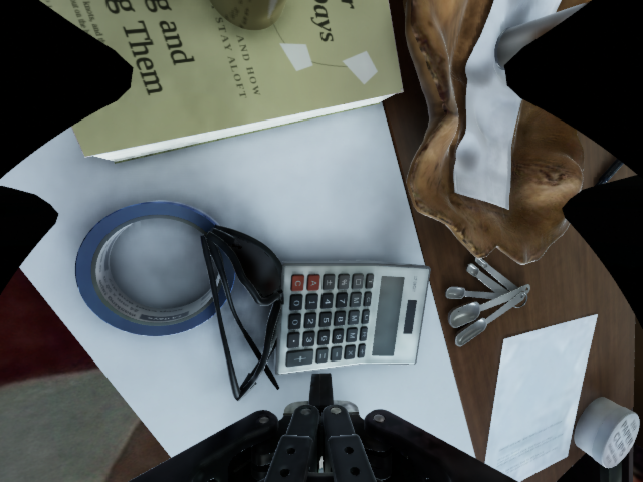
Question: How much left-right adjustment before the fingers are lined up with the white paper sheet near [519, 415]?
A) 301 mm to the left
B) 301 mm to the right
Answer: B

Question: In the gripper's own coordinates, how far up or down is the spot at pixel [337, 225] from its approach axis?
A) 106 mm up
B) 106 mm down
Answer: A

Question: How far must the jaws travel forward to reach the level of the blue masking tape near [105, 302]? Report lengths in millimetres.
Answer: 9 mm

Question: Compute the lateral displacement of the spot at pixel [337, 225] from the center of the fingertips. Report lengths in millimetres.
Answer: 14 mm to the right

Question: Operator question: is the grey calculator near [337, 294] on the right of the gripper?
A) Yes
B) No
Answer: A

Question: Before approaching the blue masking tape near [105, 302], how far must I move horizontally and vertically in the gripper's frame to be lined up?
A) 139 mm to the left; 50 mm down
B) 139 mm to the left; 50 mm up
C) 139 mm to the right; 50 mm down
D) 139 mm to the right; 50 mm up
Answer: B

